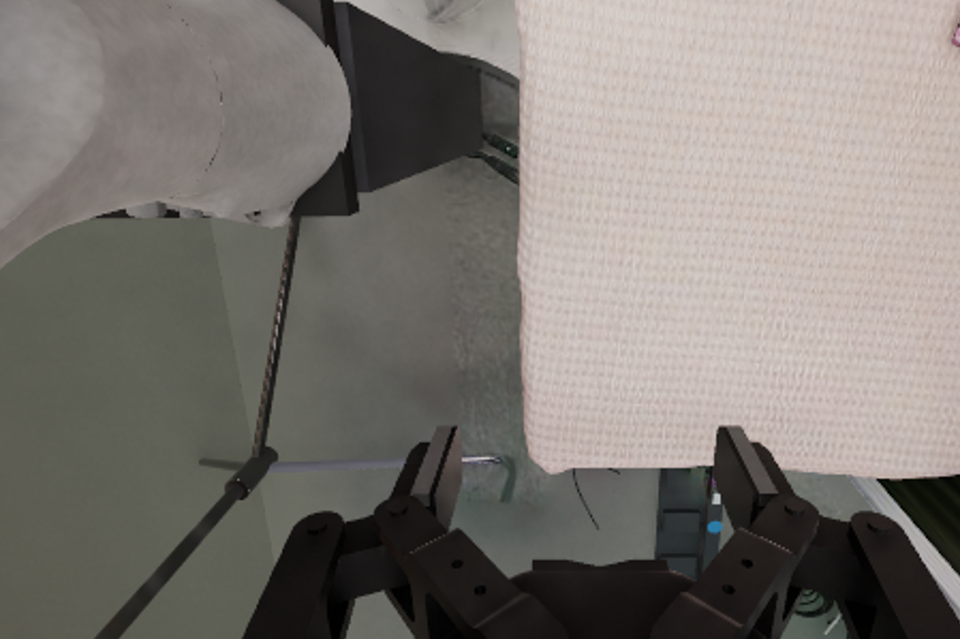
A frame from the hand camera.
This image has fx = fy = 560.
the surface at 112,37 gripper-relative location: left: 18.7 cm, then up: 13.4 cm, then forward: 7.9 cm
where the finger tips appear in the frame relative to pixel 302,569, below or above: above
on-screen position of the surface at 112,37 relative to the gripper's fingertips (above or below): above
